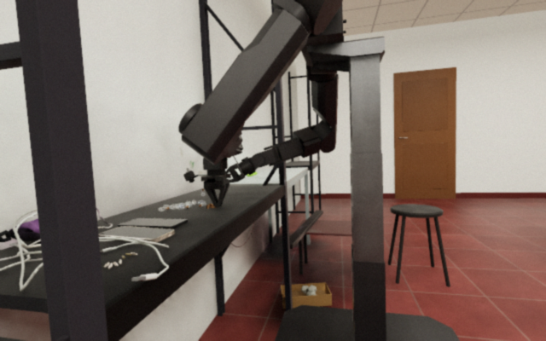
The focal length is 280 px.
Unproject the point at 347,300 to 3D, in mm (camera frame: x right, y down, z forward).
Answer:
(437, 761, 1642)

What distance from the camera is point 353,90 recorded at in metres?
0.716

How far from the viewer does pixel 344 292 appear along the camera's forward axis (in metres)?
1.731

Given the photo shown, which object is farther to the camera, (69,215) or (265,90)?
(265,90)

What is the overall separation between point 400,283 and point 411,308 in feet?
0.944

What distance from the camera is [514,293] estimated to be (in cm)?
163.9

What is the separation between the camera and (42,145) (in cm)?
26.9

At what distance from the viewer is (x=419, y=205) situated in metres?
1.970

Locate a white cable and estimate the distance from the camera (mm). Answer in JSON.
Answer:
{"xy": [142, 278], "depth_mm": 368}

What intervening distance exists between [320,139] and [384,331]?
717 mm

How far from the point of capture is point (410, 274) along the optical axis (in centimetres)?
194.2

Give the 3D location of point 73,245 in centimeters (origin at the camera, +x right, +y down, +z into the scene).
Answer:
(-20.4, 7.6, 28.7)

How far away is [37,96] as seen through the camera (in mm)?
266

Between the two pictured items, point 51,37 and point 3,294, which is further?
point 3,294

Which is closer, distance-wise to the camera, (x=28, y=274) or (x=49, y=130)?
(x=49, y=130)

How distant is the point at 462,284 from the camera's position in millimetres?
1772

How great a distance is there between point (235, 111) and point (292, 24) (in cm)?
20.5

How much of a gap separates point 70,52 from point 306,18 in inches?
17.02
